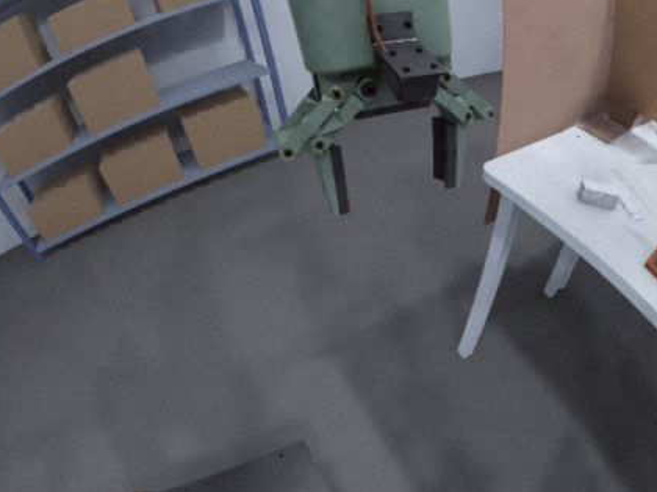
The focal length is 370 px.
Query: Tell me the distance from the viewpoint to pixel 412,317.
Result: 1371 millimeters, roughly.
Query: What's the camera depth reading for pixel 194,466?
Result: Looks like 995 millimeters.
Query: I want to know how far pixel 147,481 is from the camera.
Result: It's roughly 944 millimeters from the lens.
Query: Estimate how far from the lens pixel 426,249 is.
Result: Pixel 426,249 sits about 1629 millimeters away.
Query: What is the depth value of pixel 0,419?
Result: Depth: 1068 millimeters.
